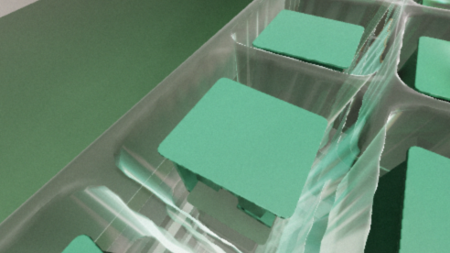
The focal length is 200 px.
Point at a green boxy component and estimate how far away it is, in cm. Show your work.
Location: (275, 162)
Edges: (178, 124), (307, 176)
Size in pixels = √((307 − 178)² + (176 − 124)²) = 139 px
True size ≈ 5.8 cm
Depth = focal length × true size / size in pixels = 200 × 5.8 / 139 = 8.3 cm
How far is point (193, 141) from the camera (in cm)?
8.7
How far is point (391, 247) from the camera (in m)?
0.068
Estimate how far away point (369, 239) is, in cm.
8.2
